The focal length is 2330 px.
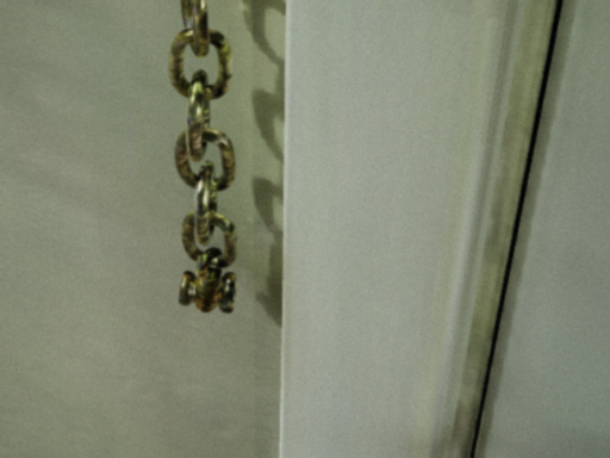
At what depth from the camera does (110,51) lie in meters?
0.528

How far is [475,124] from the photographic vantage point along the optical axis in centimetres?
46.6

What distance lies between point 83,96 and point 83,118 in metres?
0.011

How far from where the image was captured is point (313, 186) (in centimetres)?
50.0

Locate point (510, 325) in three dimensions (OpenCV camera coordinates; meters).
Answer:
(0.048, 0.023, 0.550)

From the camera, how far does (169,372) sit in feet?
2.177

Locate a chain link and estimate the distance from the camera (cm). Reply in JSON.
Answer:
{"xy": [215, 285], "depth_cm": 57.0}

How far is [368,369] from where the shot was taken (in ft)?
1.867

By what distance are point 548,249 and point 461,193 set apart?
0.033 m

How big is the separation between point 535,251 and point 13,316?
213 mm

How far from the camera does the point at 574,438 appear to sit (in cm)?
58.4

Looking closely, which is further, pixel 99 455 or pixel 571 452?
pixel 99 455

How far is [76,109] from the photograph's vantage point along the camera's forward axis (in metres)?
0.557

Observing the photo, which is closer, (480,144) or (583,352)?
(480,144)

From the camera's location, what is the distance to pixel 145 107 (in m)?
0.542

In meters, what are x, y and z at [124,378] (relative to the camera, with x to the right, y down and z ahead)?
(-0.053, 0.044, 0.682)

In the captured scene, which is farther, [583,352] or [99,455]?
[99,455]

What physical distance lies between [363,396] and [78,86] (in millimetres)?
108
